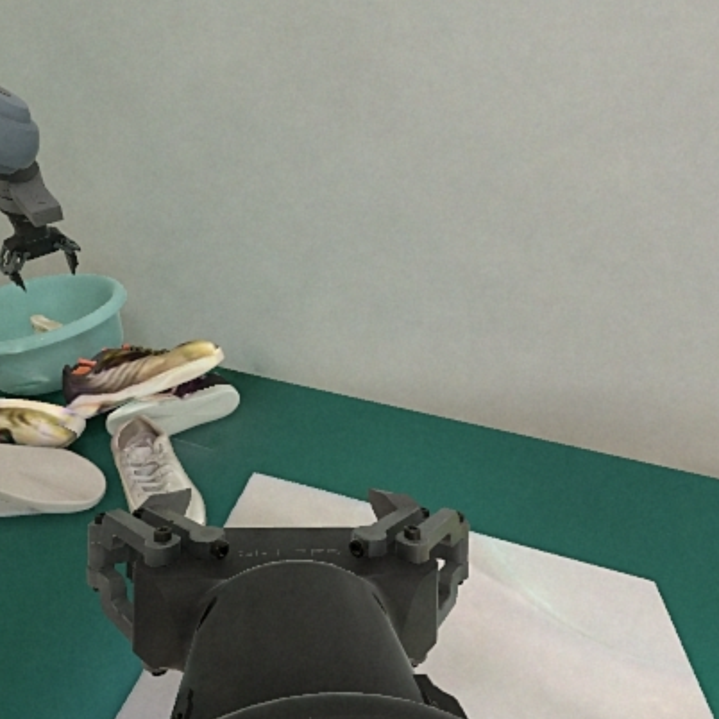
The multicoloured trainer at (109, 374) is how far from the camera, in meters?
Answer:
Depth: 0.530 m.
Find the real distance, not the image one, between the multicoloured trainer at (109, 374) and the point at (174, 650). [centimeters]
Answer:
Roughly 59.2 cm.
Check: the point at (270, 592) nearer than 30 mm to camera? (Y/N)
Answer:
N
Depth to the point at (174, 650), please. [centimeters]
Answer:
Depth: 7.9 cm.
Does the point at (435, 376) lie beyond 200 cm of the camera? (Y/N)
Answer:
N
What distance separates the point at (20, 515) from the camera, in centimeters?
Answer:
41.6 cm.
